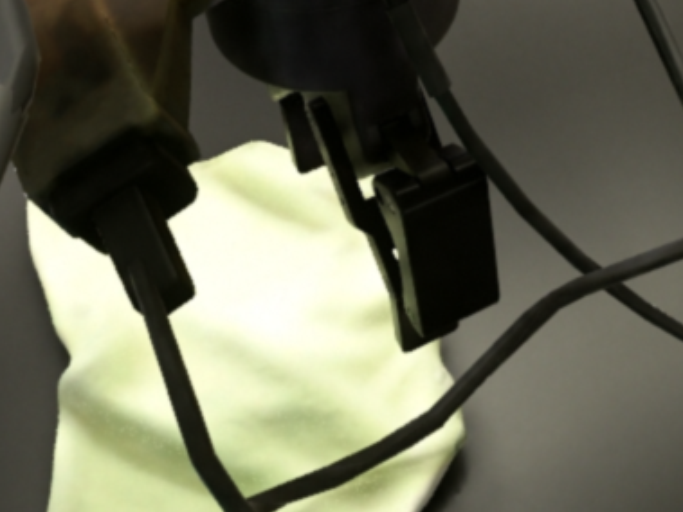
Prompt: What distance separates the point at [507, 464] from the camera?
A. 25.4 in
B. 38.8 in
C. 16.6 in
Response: A. 25.4 in

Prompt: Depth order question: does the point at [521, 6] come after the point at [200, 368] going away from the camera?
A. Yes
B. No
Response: A. Yes

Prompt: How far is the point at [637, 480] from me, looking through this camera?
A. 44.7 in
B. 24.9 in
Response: B. 24.9 in

